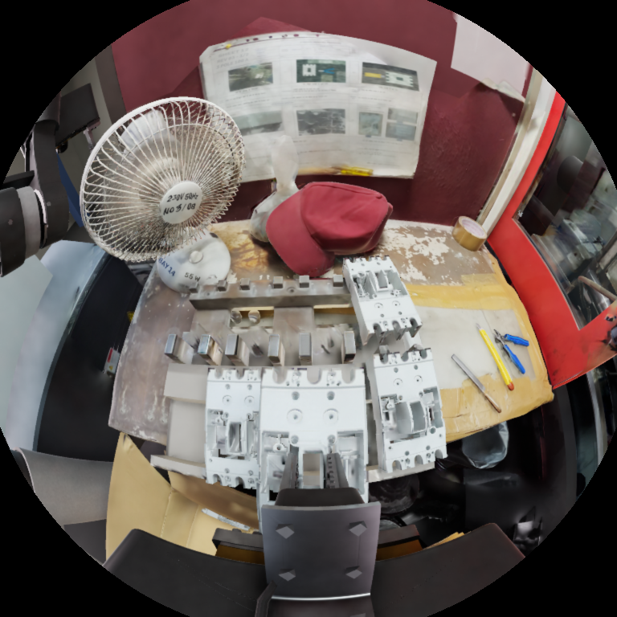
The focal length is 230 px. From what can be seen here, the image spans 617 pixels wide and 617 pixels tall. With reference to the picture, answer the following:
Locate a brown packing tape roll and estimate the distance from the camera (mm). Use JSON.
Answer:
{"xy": [466, 238], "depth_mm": 484}

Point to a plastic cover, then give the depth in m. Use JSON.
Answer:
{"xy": [238, 406], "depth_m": 0.213}

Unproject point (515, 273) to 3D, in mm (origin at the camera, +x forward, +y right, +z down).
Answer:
(436, 567, -96)

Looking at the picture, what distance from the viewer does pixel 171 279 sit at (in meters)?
0.409

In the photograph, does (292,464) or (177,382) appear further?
(177,382)

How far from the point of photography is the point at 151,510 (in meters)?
0.263

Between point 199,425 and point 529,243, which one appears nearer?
point 199,425

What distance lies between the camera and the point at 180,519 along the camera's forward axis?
31.1 cm

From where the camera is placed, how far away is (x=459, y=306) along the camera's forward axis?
0.392 m

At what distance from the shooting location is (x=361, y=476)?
128 millimetres

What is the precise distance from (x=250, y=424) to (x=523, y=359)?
529 mm

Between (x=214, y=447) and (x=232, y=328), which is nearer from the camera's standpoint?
(x=214, y=447)

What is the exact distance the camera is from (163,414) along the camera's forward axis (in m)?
0.292

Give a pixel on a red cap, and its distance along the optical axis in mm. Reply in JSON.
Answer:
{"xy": [356, 218], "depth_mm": 389}

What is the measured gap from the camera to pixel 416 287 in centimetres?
42.2

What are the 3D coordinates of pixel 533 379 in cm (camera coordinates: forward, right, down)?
(29.3, 47.4, 15.0)

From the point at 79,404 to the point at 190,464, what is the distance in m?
0.940

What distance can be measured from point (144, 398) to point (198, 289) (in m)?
0.219

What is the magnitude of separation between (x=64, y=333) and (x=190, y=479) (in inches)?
31.34

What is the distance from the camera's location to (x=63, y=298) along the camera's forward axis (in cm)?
59.3
